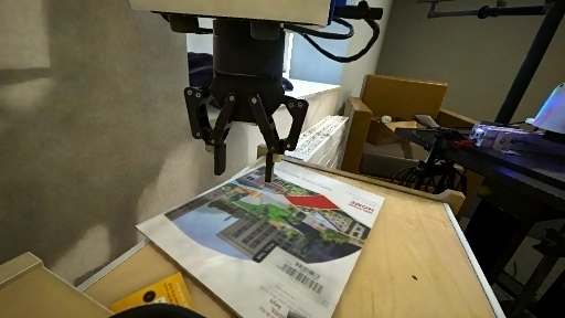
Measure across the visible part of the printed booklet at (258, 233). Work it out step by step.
Actual size ≈ 22.0 cm
Edge pixels: (185, 201), (349, 274)
Size in the image = √((349 - 185)² + (274 - 201)²) = 180 px
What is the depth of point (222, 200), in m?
0.316
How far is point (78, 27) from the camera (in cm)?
22.8
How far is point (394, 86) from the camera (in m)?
1.632
